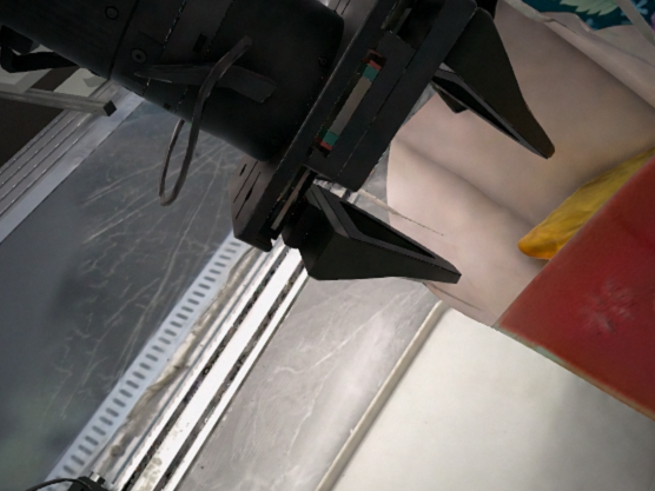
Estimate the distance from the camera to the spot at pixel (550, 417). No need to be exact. approx. 44 centimeters
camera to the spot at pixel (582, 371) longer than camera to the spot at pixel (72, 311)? nope
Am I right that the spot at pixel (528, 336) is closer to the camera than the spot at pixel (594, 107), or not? yep
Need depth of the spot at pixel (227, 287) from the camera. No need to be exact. approx. 61 centimeters
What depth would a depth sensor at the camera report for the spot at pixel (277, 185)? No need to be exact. approx. 17 centimeters
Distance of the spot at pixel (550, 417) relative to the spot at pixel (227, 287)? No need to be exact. approx. 35 centimeters
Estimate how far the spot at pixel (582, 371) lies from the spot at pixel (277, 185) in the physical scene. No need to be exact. approx. 15 centimeters
